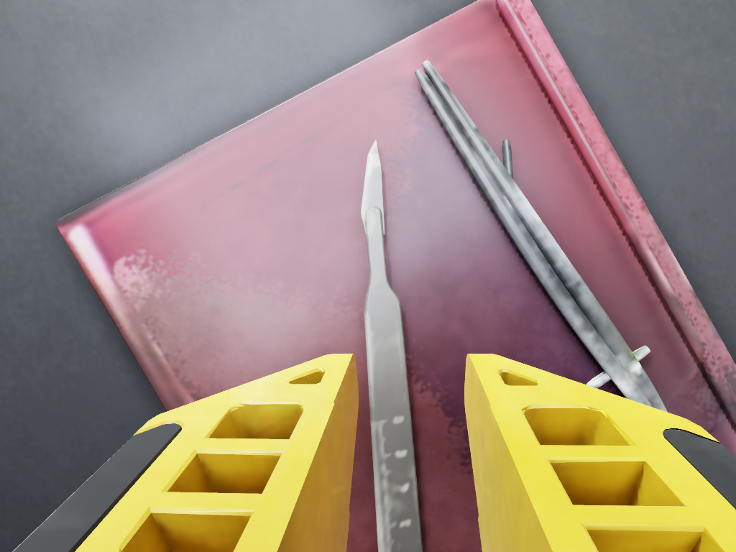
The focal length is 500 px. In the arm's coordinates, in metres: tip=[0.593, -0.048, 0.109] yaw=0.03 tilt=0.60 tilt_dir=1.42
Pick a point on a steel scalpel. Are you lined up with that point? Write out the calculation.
Steel scalpel: at (389, 430)
Going straight down, the gripper lands at: (388, 339)
Error right in the image: about -0.001 m
Error up in the image: about -0.025 m
Image right, in the arm's axes = (cos(yaw), sin(yaw)) = (cos(0.03), sin(0.03)) = (1.000, 0.030)
Image up, in the arm's axes = (-sin(yaw), cos(yaw)) = (-0.030, 1.000)
Move = error right * image right + error up * image up = -0.001 * (1.000, 0.030) + (-0.025) * (-0.030, 1.000) = (0.000, -0.025) m
Target = tip + move = (0.593, -0.048) + (0.000, -0.025) = (0.593, -0.073) m
Length of the move = sqrt(0.000^2 + (-0.025)^2) = 0.025 m
Lined up (within 0.02 m)? 0.025 >= 0.02, so no
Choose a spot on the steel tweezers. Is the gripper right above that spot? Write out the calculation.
Steel tweezers: at (538, 251)
Going straight down, the gripper lands at: (388, 339)
Error right in the image: about 0.042 m
Error up in the image: about 0.024 m
Image right, in the arm's axes = (cos(yaw), sin(yaw)) = (cos(0.03), sin(0.03)) = (1.000, 0.030)
Image up, in the arm's axes = (-sin(yaw), cos(yaw)) = (-0.030, 1.000)
Move = error right * image right + error up * image up = 0.042 * (1.000, 0.030) + 0.024 * (-0.030, 1.000) = (0.041, 0.025) m
Target = tip + move = (0.593, -0.048) + (0.041, 0.025) = (0.634, -0.023) m
Length of the move = sqrt(0.041^2 + 0.025^2) = 0.048 m
Lined up (within 0.02 m)? 0.048 >= 0.02, so no
